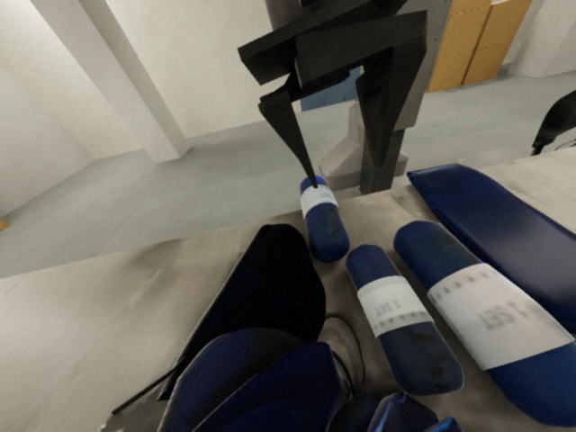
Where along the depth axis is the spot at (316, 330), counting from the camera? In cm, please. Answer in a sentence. I'd say 14.2 centimeters.
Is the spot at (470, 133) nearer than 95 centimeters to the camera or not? no
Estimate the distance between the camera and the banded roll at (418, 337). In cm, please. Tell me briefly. About 11.0 centimeters.
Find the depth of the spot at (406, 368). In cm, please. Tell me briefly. Approximately 10.6 centimeters.
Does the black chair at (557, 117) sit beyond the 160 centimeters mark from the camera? no
